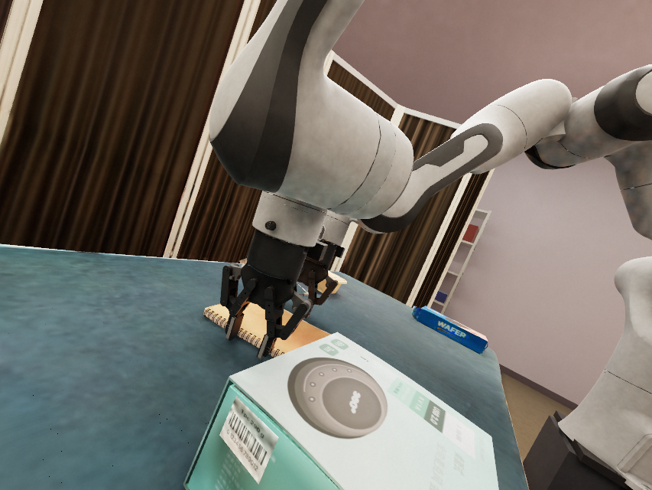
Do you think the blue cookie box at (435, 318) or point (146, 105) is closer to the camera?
Should be point (146, 105).

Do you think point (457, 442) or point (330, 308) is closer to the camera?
Should be point (457, 442).

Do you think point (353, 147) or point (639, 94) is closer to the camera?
Should be point (353, 147).

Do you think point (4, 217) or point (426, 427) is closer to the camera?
Should be point (426, 427).

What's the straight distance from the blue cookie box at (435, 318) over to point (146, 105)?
That's roughly 114.1 cm.

